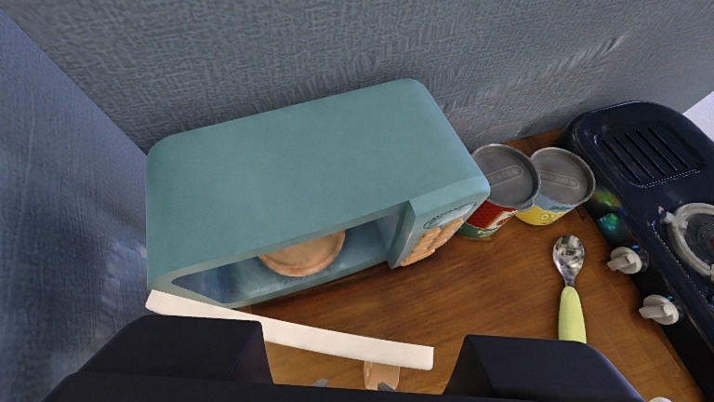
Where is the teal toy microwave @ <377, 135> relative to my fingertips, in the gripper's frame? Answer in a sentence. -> Go 13 mm to the right, 96 mm up and 117 mm forward.
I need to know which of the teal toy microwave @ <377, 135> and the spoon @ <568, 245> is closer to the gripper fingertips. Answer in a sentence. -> I'd say the teal toy microwave.
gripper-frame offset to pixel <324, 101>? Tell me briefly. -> 25 mm to the left, 118 mm up and 136 mm forward.
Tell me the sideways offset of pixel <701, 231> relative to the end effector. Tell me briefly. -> Probably 331 mm to the right.
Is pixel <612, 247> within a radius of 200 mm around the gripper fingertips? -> no
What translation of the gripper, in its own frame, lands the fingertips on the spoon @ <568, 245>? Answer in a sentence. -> In the end effector's own frame, reaching the spoon @ <568, 245> takes a move of 223 mm to the right, 32 mm down and 207 mm forward.
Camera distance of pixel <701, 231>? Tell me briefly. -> Approximately 310 mm.
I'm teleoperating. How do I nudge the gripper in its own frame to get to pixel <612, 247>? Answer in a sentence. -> Using the gripper's own axes, the move from the fingertips to pixel <612, 247> is 271 mm to the right, 34 mm down and 209 mm forward.
